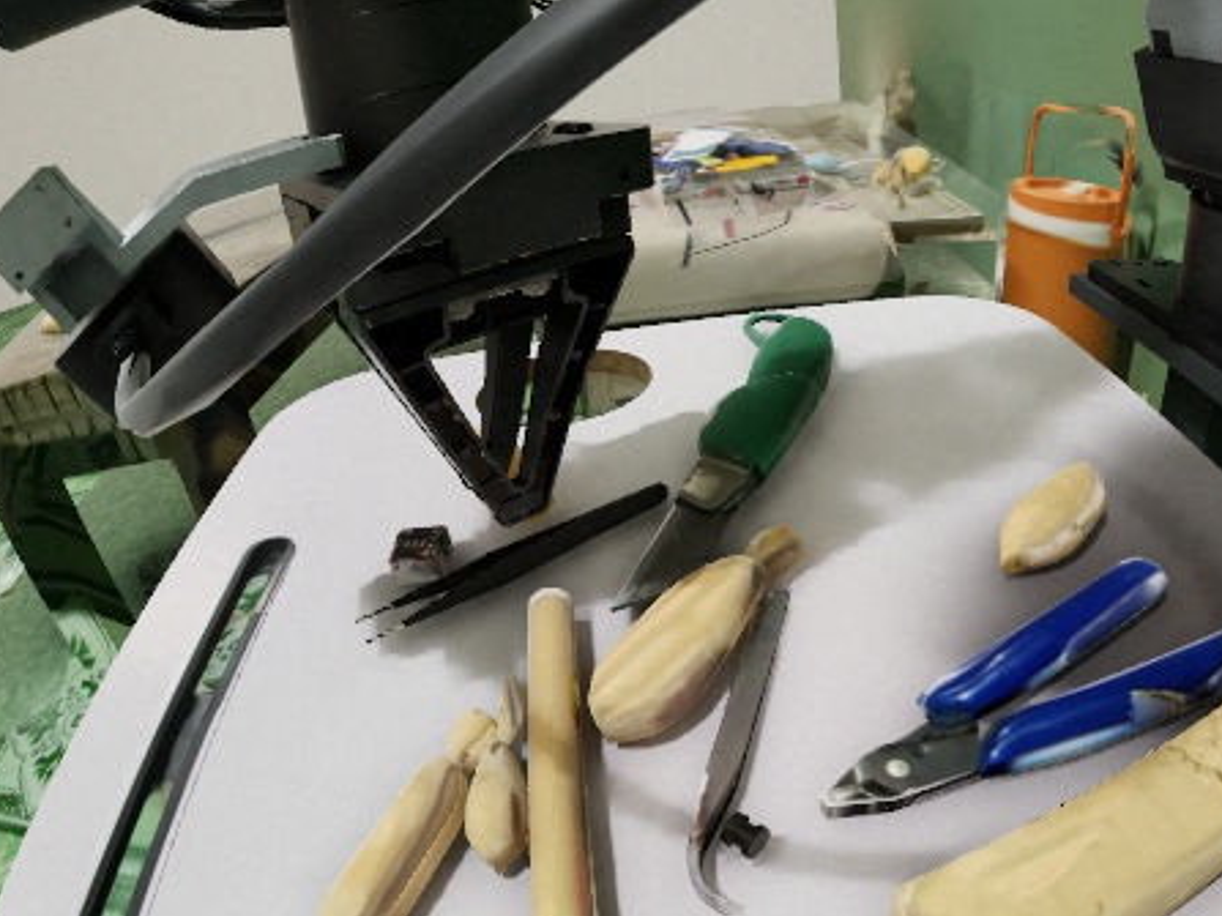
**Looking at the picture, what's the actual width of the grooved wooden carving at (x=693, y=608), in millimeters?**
23 mm

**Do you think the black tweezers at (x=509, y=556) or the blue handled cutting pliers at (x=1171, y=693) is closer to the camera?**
the blue handled cutting pliers

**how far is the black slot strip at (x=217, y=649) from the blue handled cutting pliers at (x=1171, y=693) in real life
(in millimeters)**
263 mm

